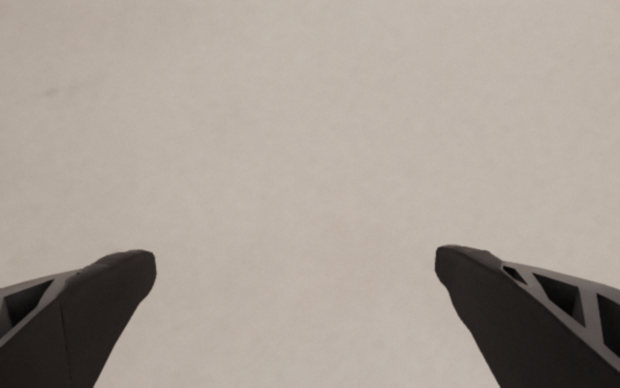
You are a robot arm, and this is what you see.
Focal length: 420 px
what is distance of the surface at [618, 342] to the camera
72 mm
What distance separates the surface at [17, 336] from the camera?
65 mm
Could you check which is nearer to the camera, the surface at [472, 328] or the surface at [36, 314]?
the surface at [36, 314]
